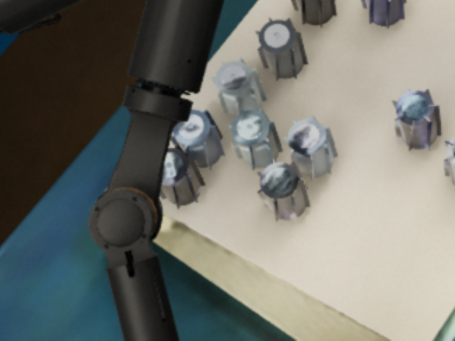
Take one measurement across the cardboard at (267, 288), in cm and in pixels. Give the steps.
True size ≈ 4.2 cm
Edge pixels: (255, 312), (275, 276)
Size in pixels = √((275 − 255)² + (312 − 276)²) = 41 px
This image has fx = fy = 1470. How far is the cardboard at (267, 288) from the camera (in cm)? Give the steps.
Distance from the camera = focal length × true size / size in pixels = 1470 × 4.2 / 41 = 150.6 cm
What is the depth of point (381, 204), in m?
1.542
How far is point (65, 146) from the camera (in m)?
1.939
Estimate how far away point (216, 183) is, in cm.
156.6
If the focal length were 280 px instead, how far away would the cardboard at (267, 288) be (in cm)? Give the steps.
Distance from the camera = focal length × true size / size in pixels = 280 × 4.2 / 41 = 28.7 cm
